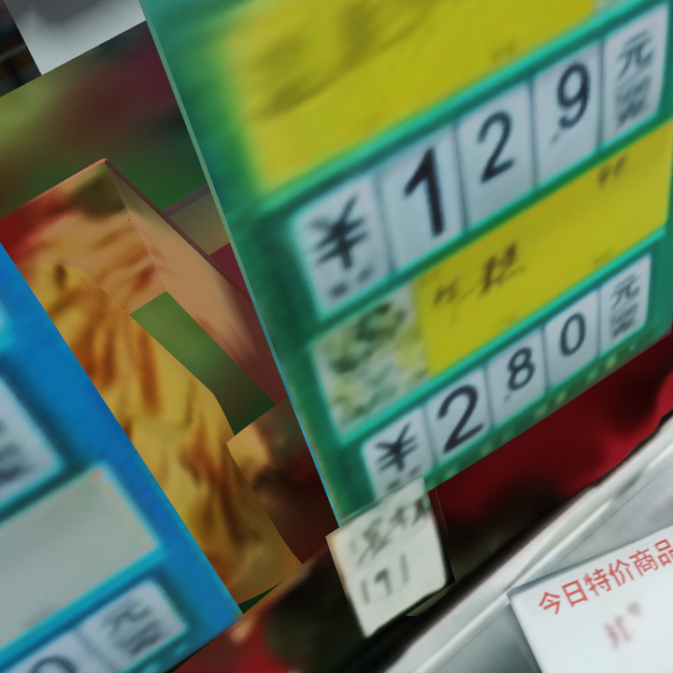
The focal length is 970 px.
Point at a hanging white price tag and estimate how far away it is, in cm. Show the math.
Location: (376, 543)
Opposite edges: (344, 590), (439, 528)
Size in the image = √((439 − 344)² + (590 − 528)²) = 113 px
True size ≈ 5.9 cm
Depth = focal length × true size ÷ size in the image = 970 × 5.9 ÷ 113 = 50.6 cm
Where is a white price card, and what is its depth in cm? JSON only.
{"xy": [653, 605], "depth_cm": 64.7}
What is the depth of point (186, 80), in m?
0.276
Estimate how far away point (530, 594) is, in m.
0.661
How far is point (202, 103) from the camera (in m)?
0.283
